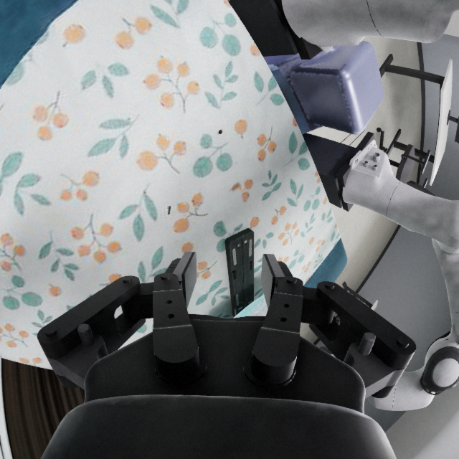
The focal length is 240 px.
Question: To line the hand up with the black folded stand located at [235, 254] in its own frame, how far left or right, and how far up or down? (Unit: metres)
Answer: Right: 0.008 m / down: 0.104 m

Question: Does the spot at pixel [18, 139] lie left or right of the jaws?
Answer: Left

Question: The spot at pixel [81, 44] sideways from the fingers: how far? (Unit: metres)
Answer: Left: 0.163 m

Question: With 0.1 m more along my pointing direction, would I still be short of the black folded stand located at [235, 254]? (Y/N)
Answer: Y

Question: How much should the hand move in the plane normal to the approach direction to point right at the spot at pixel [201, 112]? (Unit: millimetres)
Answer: Left: 40 mm / up: 144 mm

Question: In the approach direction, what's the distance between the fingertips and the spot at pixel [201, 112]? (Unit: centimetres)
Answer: 19.0 cm

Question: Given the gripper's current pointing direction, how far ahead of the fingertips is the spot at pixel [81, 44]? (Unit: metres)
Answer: 0.072 m

